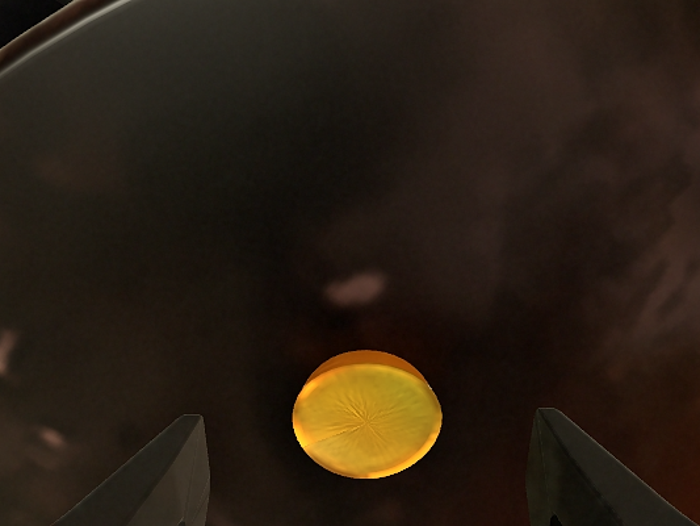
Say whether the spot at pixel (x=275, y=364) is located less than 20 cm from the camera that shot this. yep
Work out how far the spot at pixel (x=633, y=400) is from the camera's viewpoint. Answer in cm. Depth: 13.0 cm.
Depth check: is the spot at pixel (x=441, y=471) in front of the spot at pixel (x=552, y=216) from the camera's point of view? nope
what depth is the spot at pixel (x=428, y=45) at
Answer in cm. Its depth is about 10.1 cm.
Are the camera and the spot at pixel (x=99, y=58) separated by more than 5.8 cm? yep
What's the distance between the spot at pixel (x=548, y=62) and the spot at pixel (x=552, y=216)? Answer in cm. Somewhere around 2.3 cm.
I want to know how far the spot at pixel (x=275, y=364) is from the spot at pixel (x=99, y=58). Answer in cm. Somewhere around 5.4 cm.
